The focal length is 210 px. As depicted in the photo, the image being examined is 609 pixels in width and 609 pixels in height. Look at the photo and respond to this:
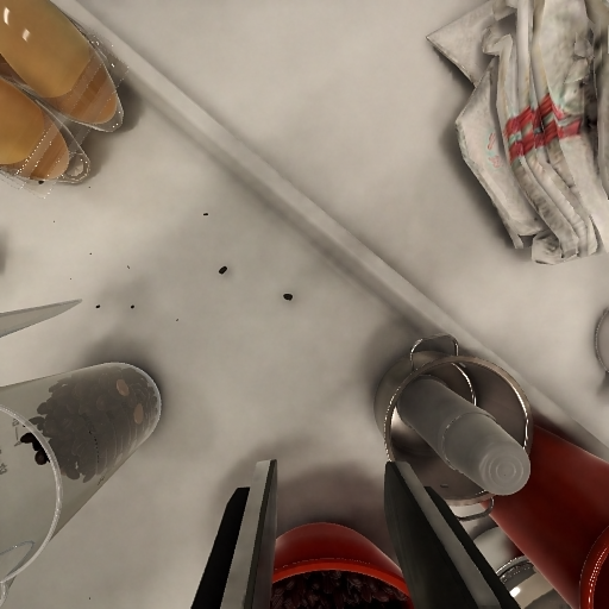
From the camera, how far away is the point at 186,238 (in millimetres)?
173

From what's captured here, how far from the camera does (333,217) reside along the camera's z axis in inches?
7.09

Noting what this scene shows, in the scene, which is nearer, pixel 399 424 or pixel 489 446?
pixel 489 446

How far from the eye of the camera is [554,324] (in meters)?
0.185

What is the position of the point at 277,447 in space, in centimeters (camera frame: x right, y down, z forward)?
(-2.2, 11.8, 17.7)

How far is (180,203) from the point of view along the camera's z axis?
172 millimetres

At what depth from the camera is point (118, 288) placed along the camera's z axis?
0.566ft

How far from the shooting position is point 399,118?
180 mm

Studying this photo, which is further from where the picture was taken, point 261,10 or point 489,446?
point 261,10

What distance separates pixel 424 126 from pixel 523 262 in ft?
0.471

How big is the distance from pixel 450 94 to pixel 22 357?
41.3 cm

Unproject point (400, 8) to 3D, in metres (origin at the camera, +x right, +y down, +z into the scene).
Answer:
(0.080, -0.247, 0.179)

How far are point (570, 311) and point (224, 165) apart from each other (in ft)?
1.032

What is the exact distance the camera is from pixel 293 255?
175mm

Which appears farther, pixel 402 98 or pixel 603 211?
pixel 402 98

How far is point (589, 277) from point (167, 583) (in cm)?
44.0

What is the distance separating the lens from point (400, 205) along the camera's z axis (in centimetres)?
18.1
